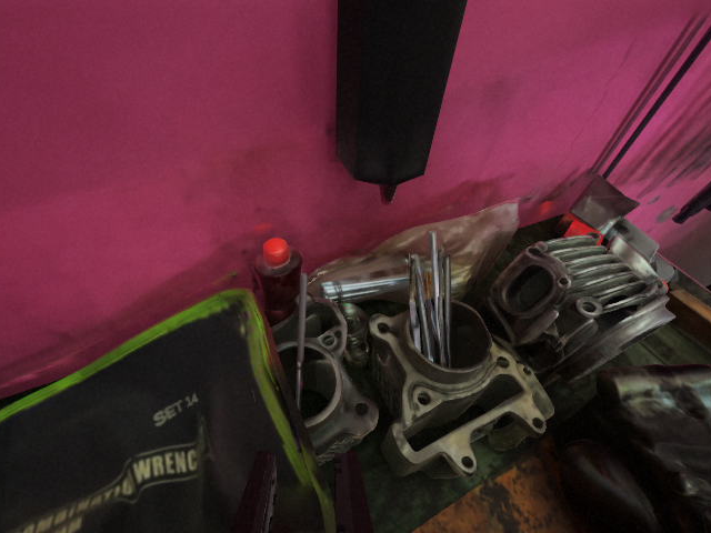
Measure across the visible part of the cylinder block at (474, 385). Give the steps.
Physical span: about 12.6 cm
Endpoints: (383, 399), (535, 377)
Span in the image = sqrt((535 - 383)^2 + (399 - 377)^2) = 154 px
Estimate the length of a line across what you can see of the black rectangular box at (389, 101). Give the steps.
Physical span: about 6.4 cm
Endpoints: (336, 101), (441, 102)
Span in the image = sqrt((441 - 336)^2 + (102 - 101)^2) = 105 px
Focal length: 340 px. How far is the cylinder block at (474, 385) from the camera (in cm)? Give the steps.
Depth = focal length * physical span / span in the image = 340 * 12.6 / 154 = 27.8 cm
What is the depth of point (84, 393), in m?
0.28
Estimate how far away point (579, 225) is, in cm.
41.1
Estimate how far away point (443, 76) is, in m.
0.19
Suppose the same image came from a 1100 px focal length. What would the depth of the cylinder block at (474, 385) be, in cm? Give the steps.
Depth = focal length * physical span / span in the image = 1100 * 12.6 / 154 = 90.0 cm
